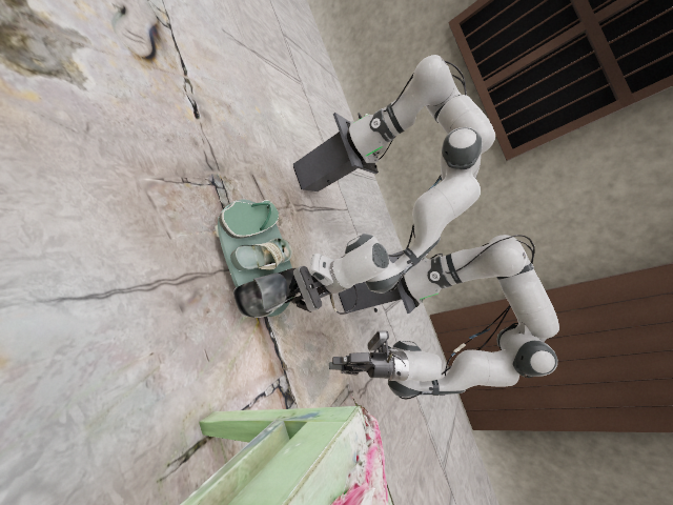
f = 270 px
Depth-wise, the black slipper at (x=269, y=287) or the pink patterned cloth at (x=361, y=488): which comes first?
the pink patterned cloth
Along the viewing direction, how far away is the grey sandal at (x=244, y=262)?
approximately 0.792 meters
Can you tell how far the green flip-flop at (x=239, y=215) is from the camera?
approximately 0.842 meters
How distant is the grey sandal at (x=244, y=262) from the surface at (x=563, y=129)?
approximately 1.902 meters
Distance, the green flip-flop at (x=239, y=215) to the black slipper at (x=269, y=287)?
approximately 0.249 meters
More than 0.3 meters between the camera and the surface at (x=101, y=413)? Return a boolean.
true
